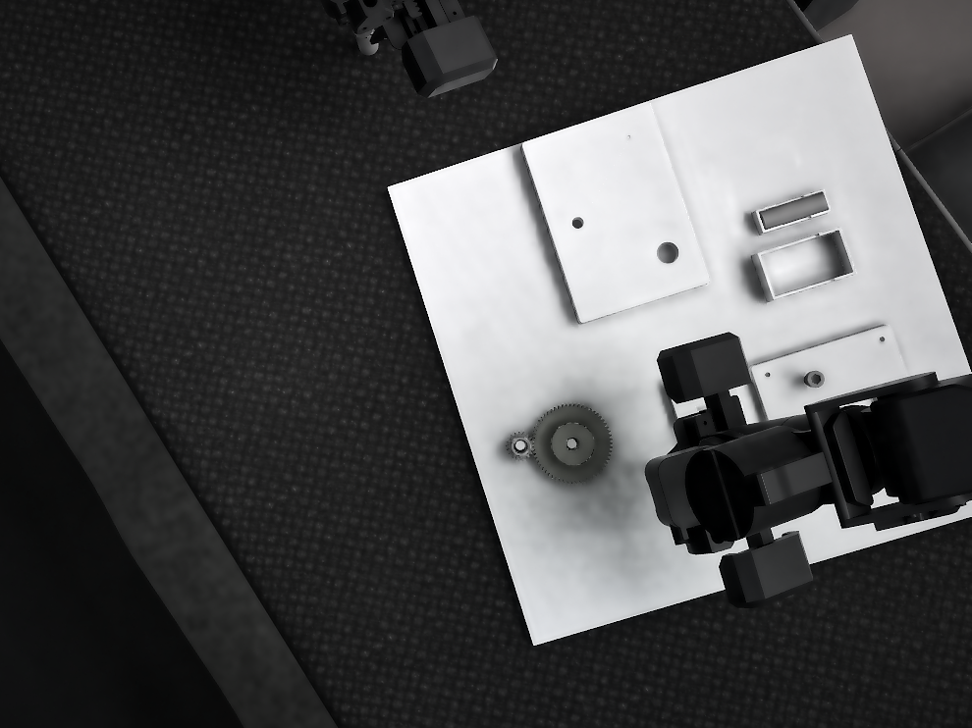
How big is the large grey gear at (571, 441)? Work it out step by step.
Physical size ≈ 5.9 cm
Opposite edges: (562, 480), (580, 407)
Size in pixels = √((580 - 562)² + (480 - 407)²) = 75 px
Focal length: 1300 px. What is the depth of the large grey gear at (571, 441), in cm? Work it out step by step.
Distance from the camera = focal length × physical size / size in pixels = 1300 × 5.9 / 75 = 102.3 cm
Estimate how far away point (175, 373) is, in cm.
107.3
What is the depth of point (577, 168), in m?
1.03
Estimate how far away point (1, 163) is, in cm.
109.6
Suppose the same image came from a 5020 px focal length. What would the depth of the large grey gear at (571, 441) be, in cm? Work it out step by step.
Distance from the camera = focal length × physical size / size in pixels = 5020 × 5.9 / 75 = 394.9 cm
